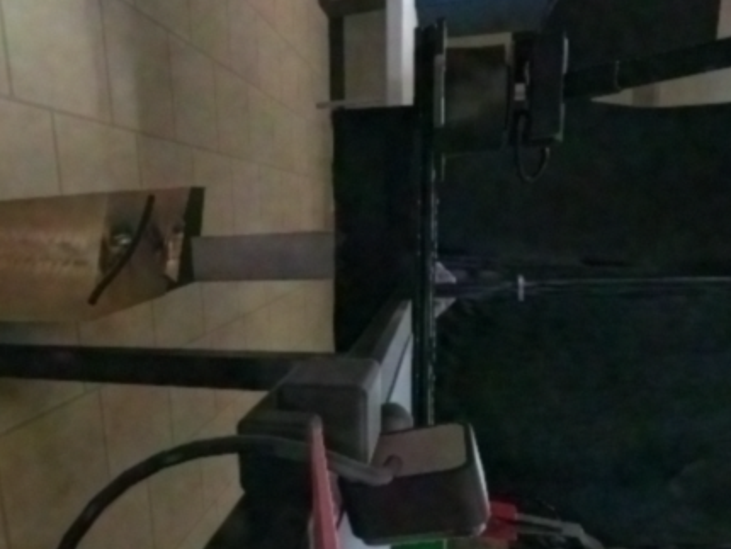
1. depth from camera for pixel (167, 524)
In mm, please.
1520 mm
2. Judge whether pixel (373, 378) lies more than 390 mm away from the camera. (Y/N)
N
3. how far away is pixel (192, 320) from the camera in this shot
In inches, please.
69.0 in
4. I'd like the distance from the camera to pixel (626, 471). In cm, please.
88.1 cm
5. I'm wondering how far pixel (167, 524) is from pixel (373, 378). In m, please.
1.627 m
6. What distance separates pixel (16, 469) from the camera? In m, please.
0.925 m
